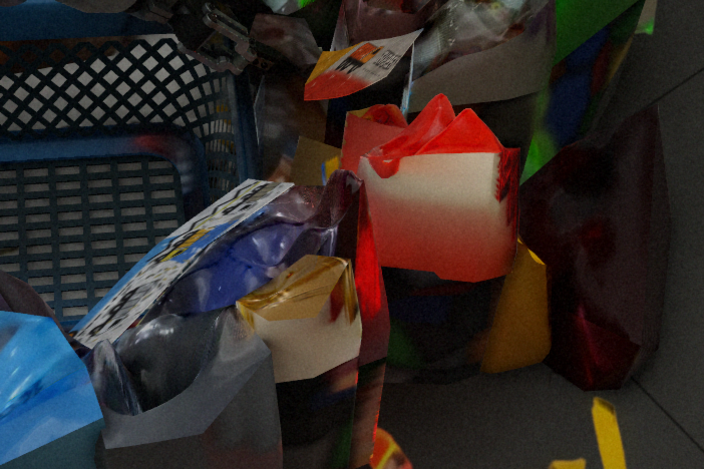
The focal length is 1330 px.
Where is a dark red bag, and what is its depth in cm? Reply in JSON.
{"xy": [593, 254], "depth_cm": 113.9}
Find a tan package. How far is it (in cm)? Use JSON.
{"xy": [326, 332], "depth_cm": 81.6}
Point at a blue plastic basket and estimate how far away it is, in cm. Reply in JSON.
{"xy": [65, 150], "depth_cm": 120.8}
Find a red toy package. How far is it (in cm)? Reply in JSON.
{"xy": [428, 162], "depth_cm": 87.4}
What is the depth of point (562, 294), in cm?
114.2
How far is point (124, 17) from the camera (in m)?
1.129
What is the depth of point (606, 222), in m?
1.150
